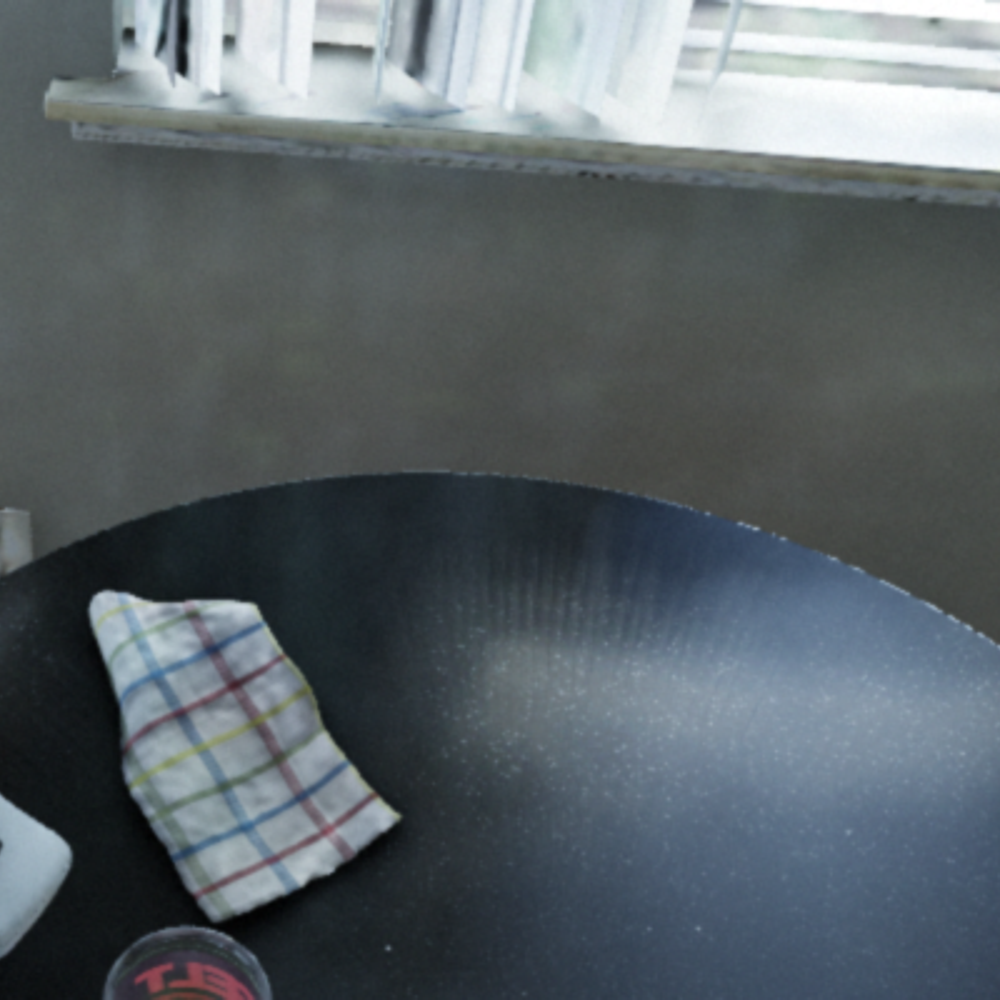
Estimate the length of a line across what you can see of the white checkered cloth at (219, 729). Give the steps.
Physical size ≈ 13.6 cm
Opposite edges: (130, 792), (302, 673)
Size in the image = √((302 - 130)² + (792 - 673)²) = 209 px
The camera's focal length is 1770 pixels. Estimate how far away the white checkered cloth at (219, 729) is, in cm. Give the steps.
Distance from the camera = focal length × physical size / size in the image = 1770 × 13.6 / 209 = 115.2 cm
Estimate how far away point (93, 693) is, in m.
1.18
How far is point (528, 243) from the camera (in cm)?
152.9
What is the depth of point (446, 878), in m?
1.10
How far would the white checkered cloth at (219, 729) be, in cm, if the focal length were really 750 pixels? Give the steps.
Distance from the camera = focal length × physical size / size in the image = 750 × 13.6 / 209 = 48.8 cm
